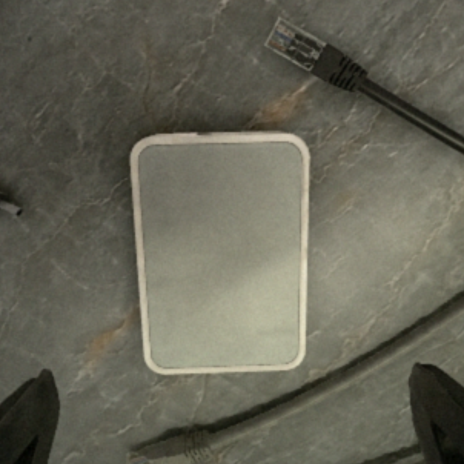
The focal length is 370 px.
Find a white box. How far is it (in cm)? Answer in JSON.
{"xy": [231, 271], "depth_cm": 15.0}
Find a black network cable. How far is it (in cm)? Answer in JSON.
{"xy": [294, 45], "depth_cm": 14.4}
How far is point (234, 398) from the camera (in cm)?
18.7
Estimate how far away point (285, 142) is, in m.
0.141
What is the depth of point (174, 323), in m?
0.154
